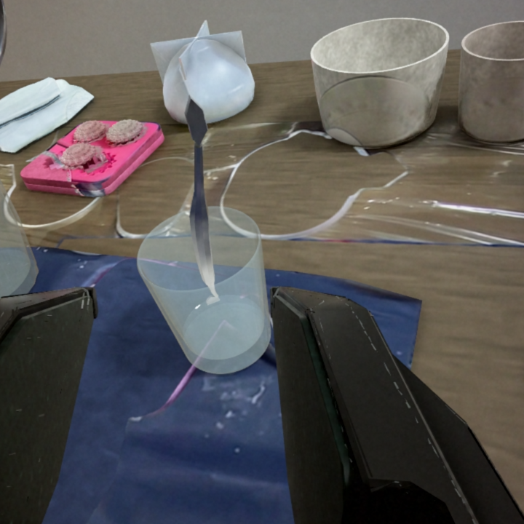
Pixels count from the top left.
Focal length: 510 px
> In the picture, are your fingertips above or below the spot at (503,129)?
below
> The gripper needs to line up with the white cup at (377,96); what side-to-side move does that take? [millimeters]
right 102 millimeters
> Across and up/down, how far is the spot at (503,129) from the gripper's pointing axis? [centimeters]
right 17.7 centimeters, then down 1.5 centimeters
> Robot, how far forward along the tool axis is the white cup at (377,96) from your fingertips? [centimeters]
roughly 24.7 centimeters
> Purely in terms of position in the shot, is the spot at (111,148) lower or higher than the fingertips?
higher
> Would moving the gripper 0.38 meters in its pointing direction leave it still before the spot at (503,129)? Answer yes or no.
no
